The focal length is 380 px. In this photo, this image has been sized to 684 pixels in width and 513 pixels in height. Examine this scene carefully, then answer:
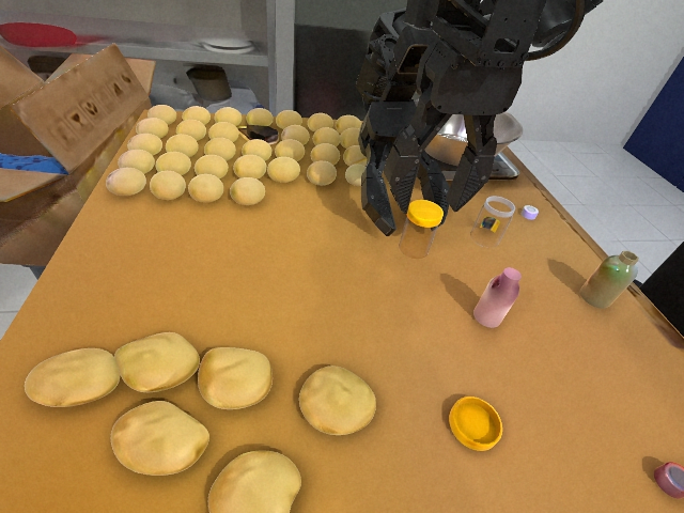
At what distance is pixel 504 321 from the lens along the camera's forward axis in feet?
1.443

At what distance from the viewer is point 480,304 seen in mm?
424

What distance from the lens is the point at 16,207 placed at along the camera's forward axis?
2.079 ft

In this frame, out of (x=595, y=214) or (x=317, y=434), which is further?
(x=595, y=214)

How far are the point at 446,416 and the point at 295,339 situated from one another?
0.163m

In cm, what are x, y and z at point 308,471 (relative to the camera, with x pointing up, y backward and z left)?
(-17.3, -30.3, 2.7)

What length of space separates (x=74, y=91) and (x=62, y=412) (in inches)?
22.13

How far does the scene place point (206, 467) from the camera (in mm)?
298

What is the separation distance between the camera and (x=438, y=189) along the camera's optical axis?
0.515m

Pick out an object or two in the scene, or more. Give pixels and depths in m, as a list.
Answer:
- yellow capped jar (414, 234): 0.474 m

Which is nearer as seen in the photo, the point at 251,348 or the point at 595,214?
the point at 251,348

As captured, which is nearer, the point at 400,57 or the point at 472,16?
the point at 472,16

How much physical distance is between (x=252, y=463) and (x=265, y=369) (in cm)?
8.0

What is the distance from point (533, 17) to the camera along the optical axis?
0.277m

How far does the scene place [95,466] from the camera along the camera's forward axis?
0.953 ft

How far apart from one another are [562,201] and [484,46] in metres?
2.110

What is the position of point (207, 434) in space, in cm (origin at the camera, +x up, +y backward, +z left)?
(-14.3, -30.4, 10.8)

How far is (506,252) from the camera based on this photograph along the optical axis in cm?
53.2
